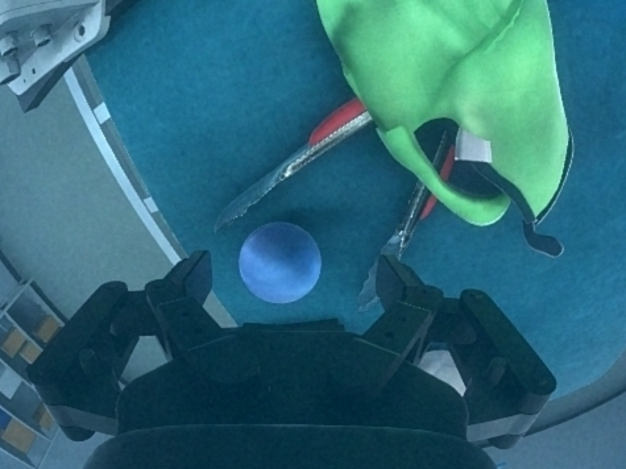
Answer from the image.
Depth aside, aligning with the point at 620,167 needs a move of 287 millimetres to the right and 61 millimetres up.
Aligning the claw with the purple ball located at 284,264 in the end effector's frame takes 7 millimetres to the left and 15 millimetres down.
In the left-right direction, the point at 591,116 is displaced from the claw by 224 millimetres to the right.
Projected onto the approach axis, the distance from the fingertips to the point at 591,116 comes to 7 millimetres.
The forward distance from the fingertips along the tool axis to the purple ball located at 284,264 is 35 millimetres.
